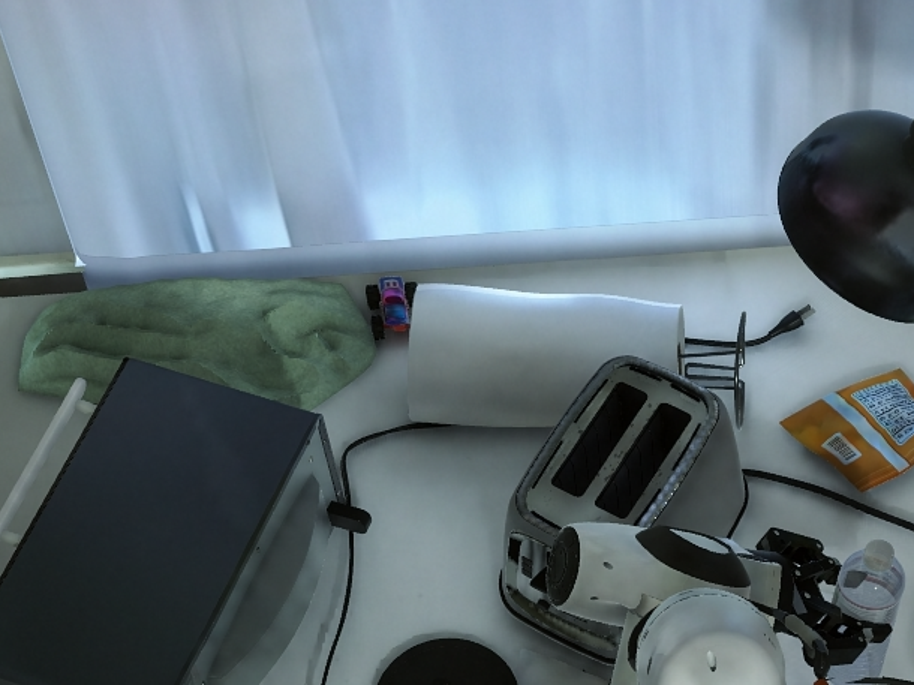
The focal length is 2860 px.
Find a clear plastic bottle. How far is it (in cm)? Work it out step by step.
Location: (874, 606)
Endpoints: (837, 577), (901, 596)
Size in the image = √((901 - 837)² + (596 - 577)²) = 67 px
Real size ≈ 5.9 cm
Distance from the camera = focal length × real size / size in the image = 2860 × 5.9 / 67 = 251.9 cm
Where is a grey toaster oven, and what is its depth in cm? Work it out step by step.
Location: (171, 582)
Endpoints: (1, 507), (311, 599)
Size in the image = √((311 - 1)² + (599 - 507)²) = 323 px
Real size ≈ 30.9 cm
Distance from the camera = focal length × real size / size in the image = 2860 × 30.9 / 323 = 273.6 cm
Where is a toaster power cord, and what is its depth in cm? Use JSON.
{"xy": [860, 507], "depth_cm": 287.2}
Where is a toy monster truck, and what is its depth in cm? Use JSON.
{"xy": [396, 320], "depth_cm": 300.7}
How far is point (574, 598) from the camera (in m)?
2.418
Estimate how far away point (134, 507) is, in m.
2.708
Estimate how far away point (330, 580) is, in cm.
288.3
